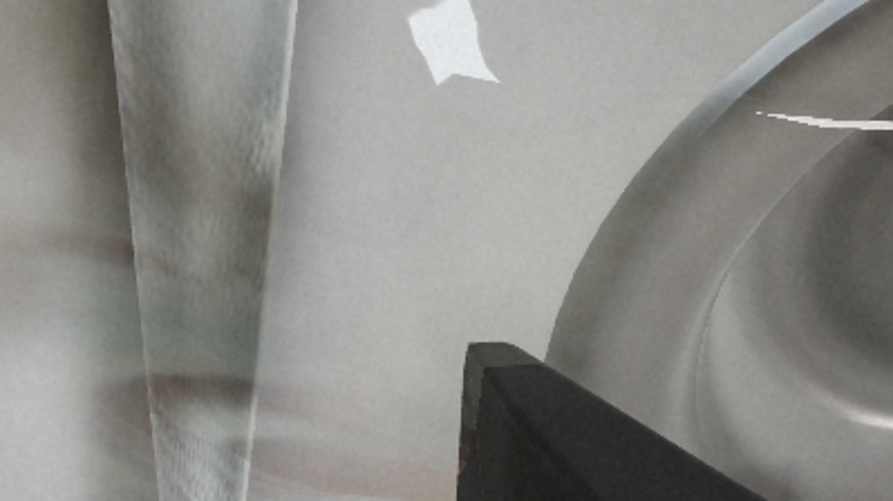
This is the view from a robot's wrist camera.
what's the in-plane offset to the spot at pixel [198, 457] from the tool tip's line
Left: 0.0 inches; down: 0.4 inches.
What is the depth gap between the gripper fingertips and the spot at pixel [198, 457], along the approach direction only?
0.5 inches.
